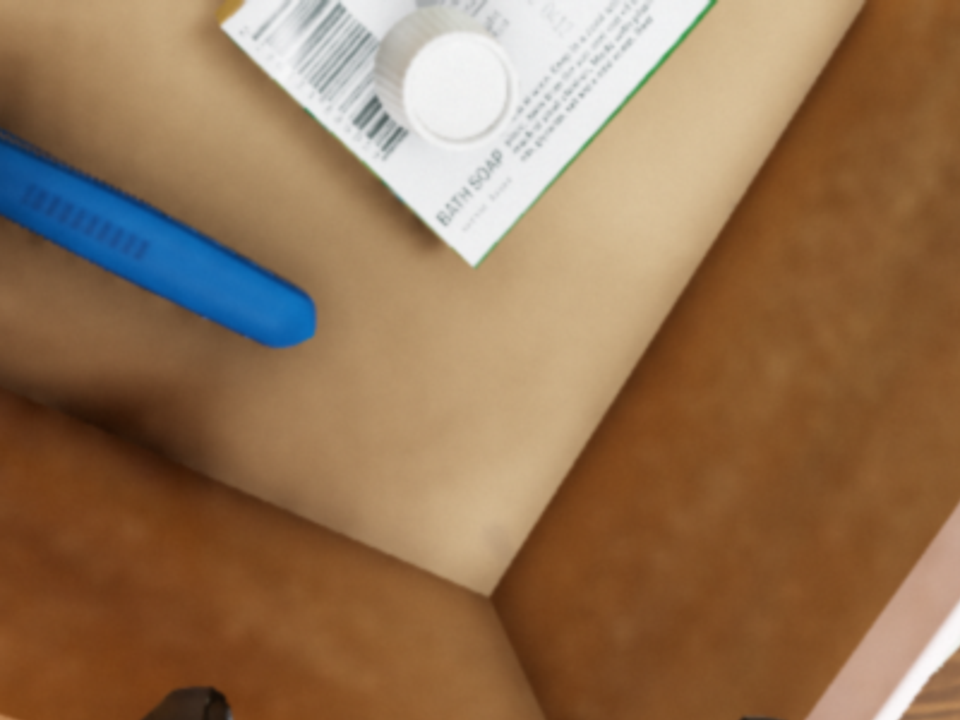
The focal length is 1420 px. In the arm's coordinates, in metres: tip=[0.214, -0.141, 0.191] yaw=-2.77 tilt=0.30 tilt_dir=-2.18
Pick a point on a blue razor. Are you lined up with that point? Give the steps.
Blue razor: at (150, 265)
Spot straight below the gripper: (268, 217)
Gap right in the image: about -0.019 m
Gap up in the image: about -0.004 m
Image right, in the arm's axes = (cos(yaw), sin(yaw)) = (cos(-2.77), sin(-2.77)) = (-0.932, -0.363)
Image up, in the arm's axes = (-sin(yaw), cos(yaw)) = (0.363, -0.932)
Move = gap right * image right + gap up * image up = -0.019 * (-0.932, -0.363) + (-0.004) * (0.363, -0.932) = (0.016, 0.011) m
Goal = tip + move = (0.214, -0.141) + (0.016, 0.011) = (0.230, -0.130) m
Length of the move = sqrt(0.016^2 + 0.011^2) = 0.019 m
Lined up (within 0.02 m)? 0.019 < 0.02, so yes
